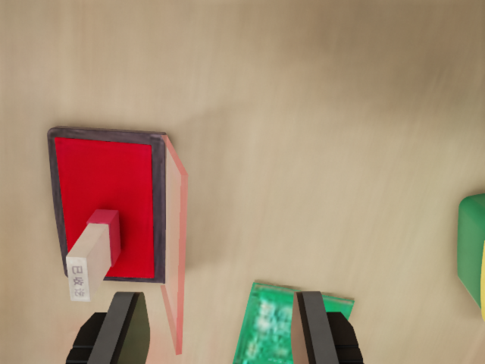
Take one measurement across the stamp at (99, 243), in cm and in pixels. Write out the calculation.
Physical size ≈ 7.0 cm
Endpoints: (70, 294), (118, 212)
Size in pixels = √((118 - 70)² + (294 - 212)²) = 95 px
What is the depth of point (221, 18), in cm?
26.7
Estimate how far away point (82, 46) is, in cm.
27.4
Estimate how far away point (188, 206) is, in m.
0.318
